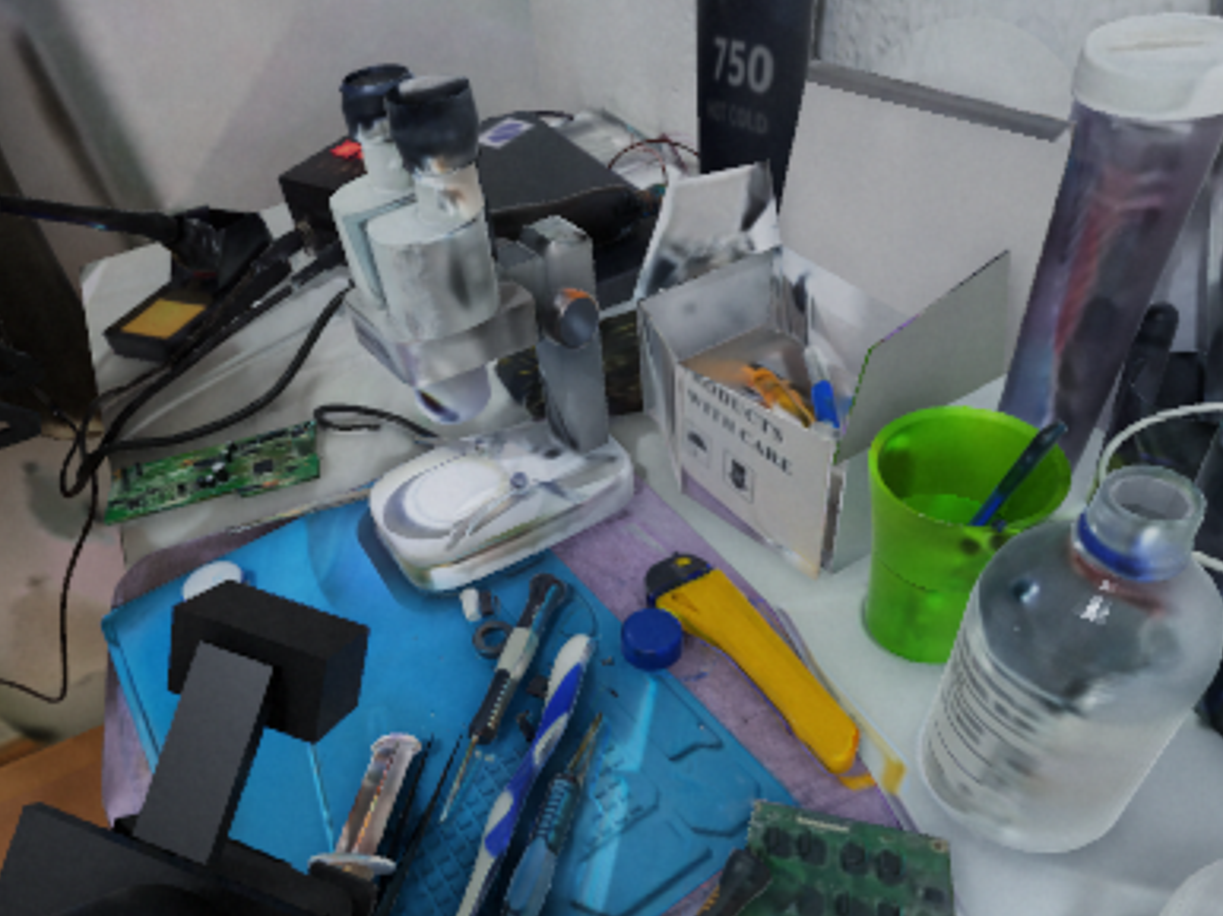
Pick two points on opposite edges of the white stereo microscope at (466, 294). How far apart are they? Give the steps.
Physical span ≈ 23.2 cm
Opposite edges: (426, 76), (515, 560)
Span in the image = √((515 − 426)² + (560 − 76)²) = 492 px
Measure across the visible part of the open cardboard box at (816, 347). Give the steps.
Physical span ≈ 24.6 cm
Opposite edges: (761, 544), (892, 79)
Span in the image = √((892 − 761)² + (544 − 79)²) = 483 px
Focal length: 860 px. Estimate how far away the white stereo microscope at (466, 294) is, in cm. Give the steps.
Distance = focal length × physical span ÷ span in the image = 860 × 23.2 ÷ 492 = 40.6 cm
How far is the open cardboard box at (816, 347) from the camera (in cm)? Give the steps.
Distance = focal length × physical span ÷ span in the image = 860 × 24.6 ÷ 483 = 43.8 cm
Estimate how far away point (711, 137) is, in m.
0.621
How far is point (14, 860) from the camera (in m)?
0.222
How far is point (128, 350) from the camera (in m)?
0.698
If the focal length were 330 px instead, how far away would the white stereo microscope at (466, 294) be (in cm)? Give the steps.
Distance = focal length × physical span ÷ span in the image = 330 × 23.2 ÷ 492 = 15.6 cm
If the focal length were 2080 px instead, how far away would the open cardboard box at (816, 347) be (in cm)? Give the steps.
Distance = focal length × physical span ÷ span in the image = 2080 × 24.6 ÷ 483 = 105.9 cm
